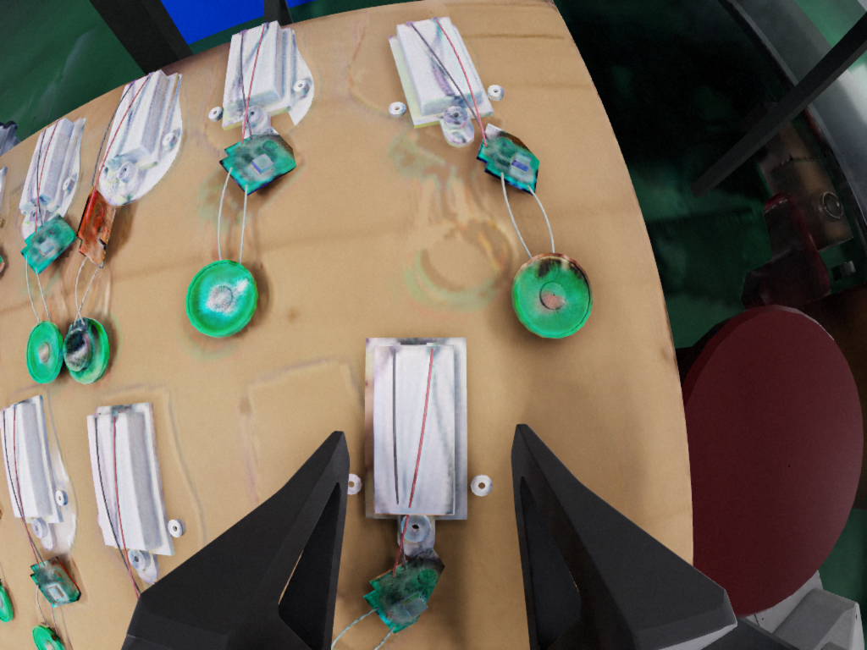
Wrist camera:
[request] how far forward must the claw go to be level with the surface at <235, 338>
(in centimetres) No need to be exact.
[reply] About 4 centimeters
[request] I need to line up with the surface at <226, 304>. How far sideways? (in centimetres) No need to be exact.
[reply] 7 centimeters to the left
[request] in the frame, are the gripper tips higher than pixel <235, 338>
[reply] No
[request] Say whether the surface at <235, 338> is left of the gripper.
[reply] Yes
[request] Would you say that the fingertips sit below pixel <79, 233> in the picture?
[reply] Yes
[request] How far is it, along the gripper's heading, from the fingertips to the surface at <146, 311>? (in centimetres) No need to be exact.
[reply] About 4 centimeters
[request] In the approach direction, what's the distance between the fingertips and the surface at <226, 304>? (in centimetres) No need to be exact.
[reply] About 4 centimeters
